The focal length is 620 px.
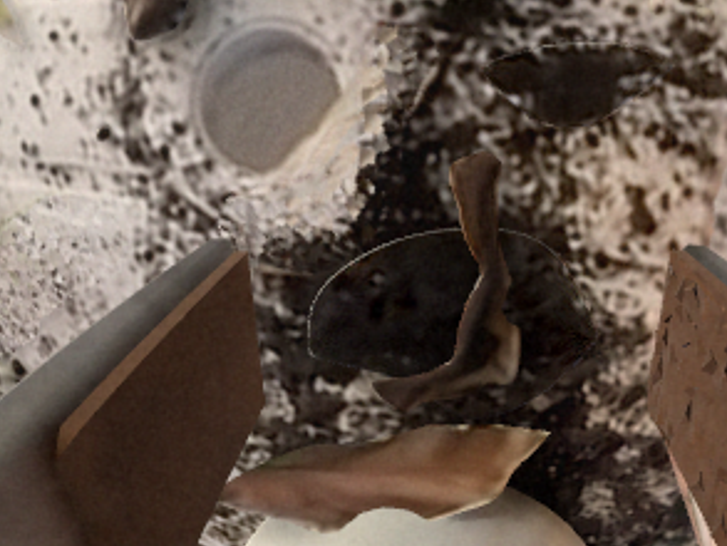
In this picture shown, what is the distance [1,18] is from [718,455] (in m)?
0.22

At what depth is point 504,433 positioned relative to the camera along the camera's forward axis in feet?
0.61

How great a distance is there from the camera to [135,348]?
0.187 feet

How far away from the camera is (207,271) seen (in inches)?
3.08

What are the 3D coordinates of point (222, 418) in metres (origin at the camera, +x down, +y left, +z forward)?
(0.018, 0.018, 0.075)

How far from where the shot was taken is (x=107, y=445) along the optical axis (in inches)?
1.85

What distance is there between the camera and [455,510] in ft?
0.53

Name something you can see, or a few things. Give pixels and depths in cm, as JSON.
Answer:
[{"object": "twisted brown scrap", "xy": [482, 318], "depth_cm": 17.6}, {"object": "dry brown leaf", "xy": [480, 465], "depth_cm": 17.8}]

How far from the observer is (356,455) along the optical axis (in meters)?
0.19

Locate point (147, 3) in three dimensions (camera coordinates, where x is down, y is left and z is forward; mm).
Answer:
(-74, 60, 154)

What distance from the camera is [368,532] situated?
154mm

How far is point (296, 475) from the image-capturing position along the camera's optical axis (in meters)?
0.18

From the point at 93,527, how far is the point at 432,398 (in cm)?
14.8
